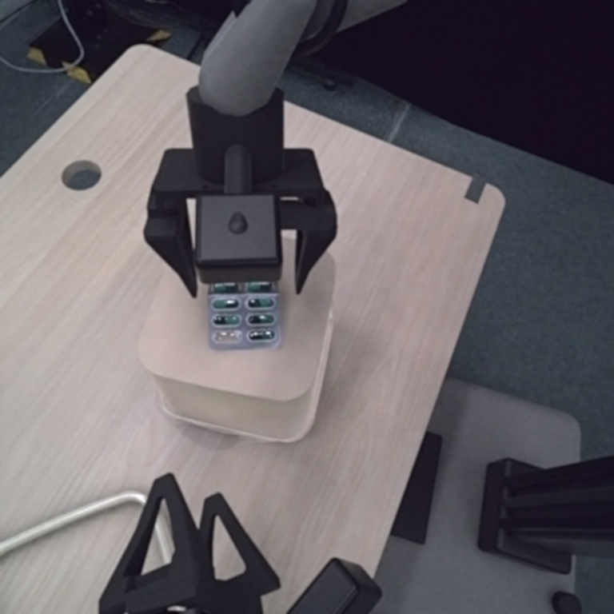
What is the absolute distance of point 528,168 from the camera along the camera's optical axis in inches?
59.05

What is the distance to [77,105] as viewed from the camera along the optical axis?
659 millimetres

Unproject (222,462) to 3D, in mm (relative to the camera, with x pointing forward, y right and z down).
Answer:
(476, -85, 157)

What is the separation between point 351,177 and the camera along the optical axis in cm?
64.3

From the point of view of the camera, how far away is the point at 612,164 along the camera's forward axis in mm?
1440

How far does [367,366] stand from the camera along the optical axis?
20.89 inches

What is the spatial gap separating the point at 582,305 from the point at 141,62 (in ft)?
4.023

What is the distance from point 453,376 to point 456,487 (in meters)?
0.354

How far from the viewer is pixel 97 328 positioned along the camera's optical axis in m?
0.525

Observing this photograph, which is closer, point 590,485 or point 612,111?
point 590,485

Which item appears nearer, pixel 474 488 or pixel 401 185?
pixel 401 185

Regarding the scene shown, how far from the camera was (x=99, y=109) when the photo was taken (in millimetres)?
659

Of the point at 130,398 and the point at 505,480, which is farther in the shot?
the point at 505,480

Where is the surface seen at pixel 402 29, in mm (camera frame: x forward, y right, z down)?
(1315, 266, -773)

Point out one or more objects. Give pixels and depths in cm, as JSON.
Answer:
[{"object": "white ring", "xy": [135, 496], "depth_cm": 43.9}]

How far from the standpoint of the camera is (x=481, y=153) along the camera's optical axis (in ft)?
4.954

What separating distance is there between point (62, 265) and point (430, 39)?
1216 mm

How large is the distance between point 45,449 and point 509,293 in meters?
1.182
